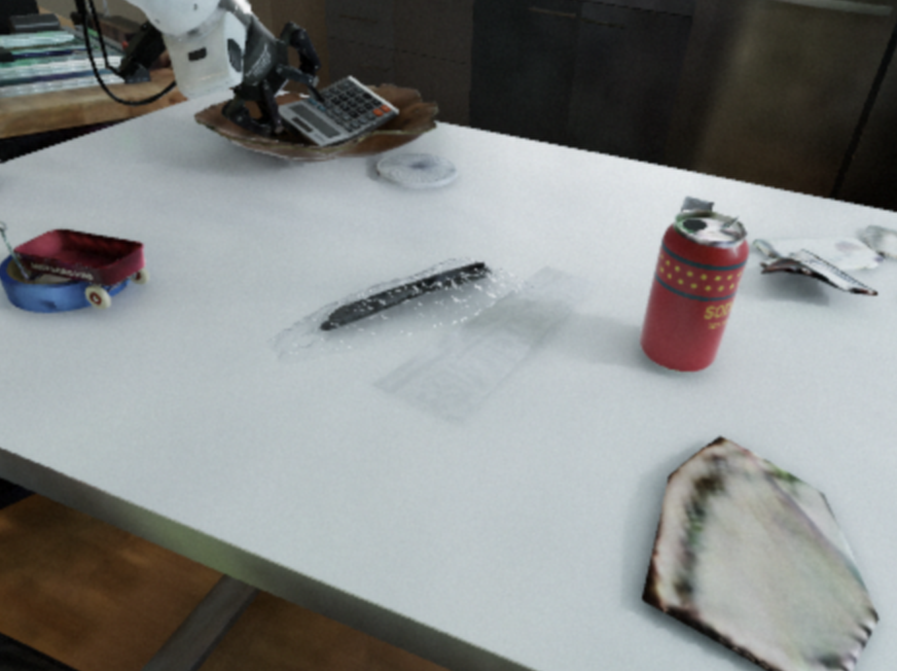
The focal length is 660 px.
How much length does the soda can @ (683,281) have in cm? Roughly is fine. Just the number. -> 13
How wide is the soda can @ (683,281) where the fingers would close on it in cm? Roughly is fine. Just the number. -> 6
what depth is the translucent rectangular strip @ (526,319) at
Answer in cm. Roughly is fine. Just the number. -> 59
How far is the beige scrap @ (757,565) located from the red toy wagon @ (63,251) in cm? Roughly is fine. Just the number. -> 61
